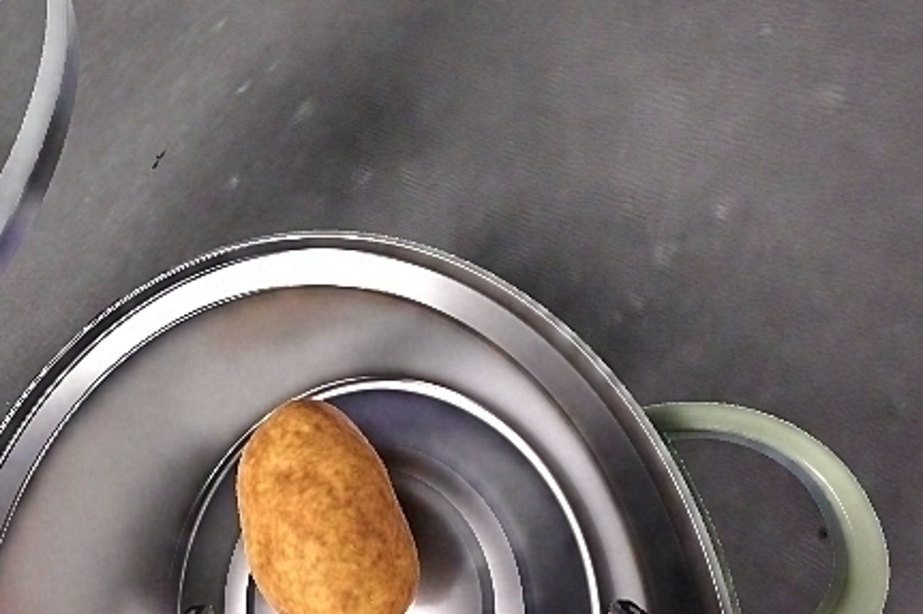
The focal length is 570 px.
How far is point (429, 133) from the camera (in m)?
0.352
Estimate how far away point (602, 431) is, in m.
0.141
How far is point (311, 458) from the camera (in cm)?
20.3
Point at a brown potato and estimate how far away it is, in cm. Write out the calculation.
Position in the image: (311, 542)
Edge pixels: (246, 554), (396, 494)
Size in the image = sqrt((396 - 246)^2 + (554 - 494)^2) = 162 px
Actual size: about 5.8 cm
Depth = focal length * actual size / size in the image = 570 * 5.8 / 162 = 20.4 cm
